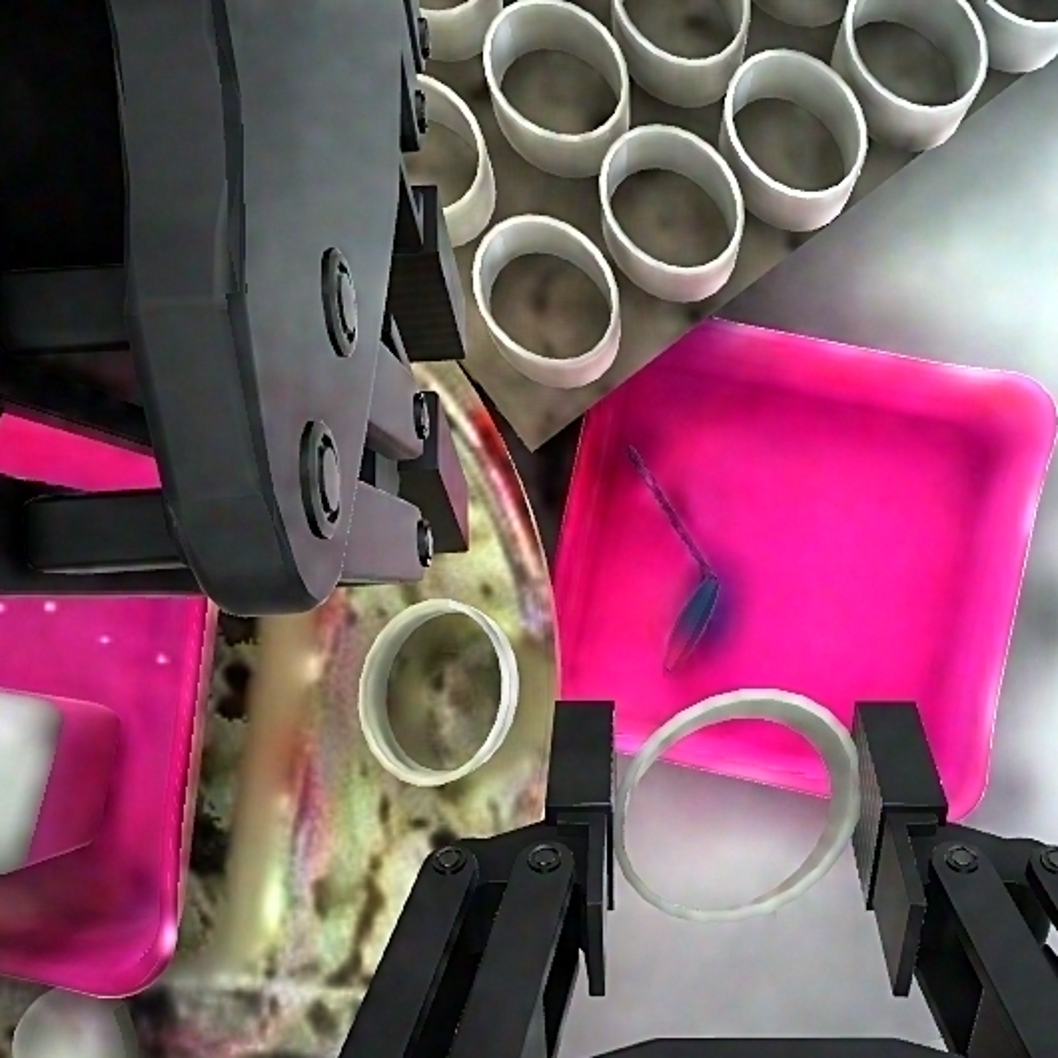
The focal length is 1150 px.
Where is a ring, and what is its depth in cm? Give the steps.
Pixel: (819, 731)
Edges: (736, 690), (736, 921)
Size in the image = 921 - 690 = 231 px
Physical size ~ 2.9 cm
Distance = focal length * physical size / size in the image = 1150 * 2.9 / 231 = 14.4 cm
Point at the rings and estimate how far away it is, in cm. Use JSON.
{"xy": [667, 78], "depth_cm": 24.9}
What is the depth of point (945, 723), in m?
0.270
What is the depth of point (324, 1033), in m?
0.223
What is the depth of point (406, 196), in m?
0.103
